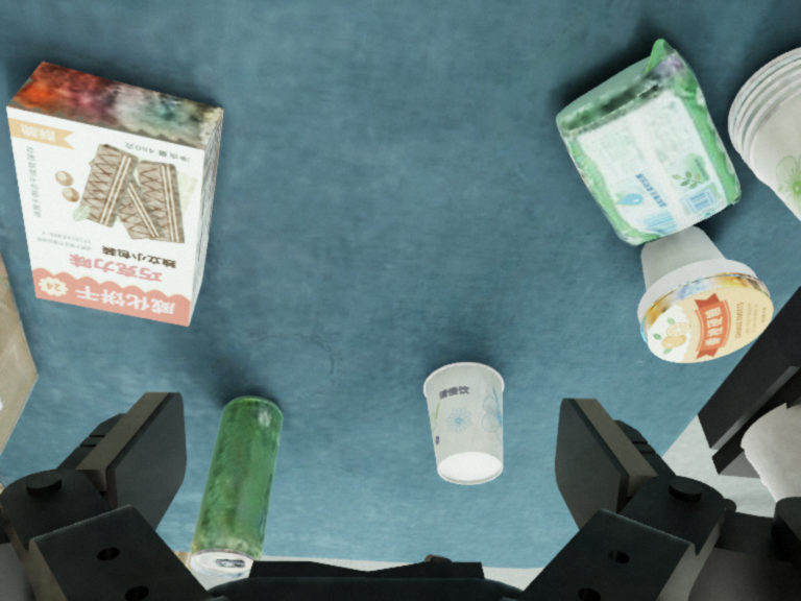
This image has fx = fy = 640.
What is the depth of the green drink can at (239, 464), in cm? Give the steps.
True size ≈ 15.2 cm
Opposite edges: (222, 577), (251, 395)
Size in pixels = sqrt((251 - 222)^2 + (577 - 395)^2) = 184 px
Depth = focal length * true size / size in pixels = 640 * 15.2 / 184 = 52.9 cm
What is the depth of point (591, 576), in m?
0.07
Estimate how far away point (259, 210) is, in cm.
43.6
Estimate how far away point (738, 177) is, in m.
0.42
